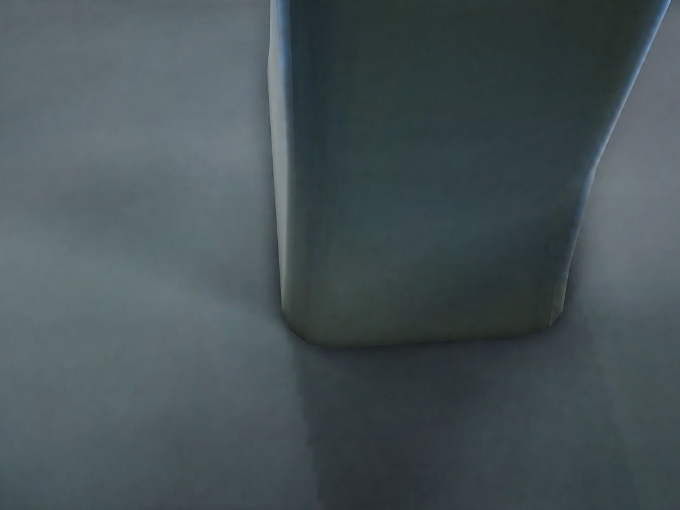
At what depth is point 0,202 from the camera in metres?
0.125

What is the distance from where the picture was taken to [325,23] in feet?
0.239

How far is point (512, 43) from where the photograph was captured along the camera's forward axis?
0.076 metres

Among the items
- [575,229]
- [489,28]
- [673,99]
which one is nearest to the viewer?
[489,28]

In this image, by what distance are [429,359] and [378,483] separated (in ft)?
0.055

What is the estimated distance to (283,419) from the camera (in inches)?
4.34

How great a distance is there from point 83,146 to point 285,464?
2.12 inches

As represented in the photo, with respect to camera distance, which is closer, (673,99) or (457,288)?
(457,288)

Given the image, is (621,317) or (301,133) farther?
(621,317)

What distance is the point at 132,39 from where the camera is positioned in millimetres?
140

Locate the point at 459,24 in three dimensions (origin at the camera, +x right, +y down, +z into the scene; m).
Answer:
(0.009, -0.018, 0.073)

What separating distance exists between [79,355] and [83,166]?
2.8cm

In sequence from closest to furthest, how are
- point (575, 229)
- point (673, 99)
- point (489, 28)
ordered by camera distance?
point (489, 28)
point (575, 229)
point (673, 99)

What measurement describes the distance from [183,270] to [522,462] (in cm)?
4.8

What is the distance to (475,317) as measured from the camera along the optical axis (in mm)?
113

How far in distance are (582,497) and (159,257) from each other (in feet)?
0.196

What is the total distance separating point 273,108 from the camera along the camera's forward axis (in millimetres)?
126

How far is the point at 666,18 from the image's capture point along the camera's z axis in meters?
0.144

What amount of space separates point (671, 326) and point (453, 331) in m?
0.028

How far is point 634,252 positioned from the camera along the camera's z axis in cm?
12.3

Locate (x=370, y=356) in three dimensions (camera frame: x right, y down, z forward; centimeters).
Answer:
(0.4, 1.3, 11.4)

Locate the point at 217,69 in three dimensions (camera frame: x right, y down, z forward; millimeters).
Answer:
(-18, -27, 137)
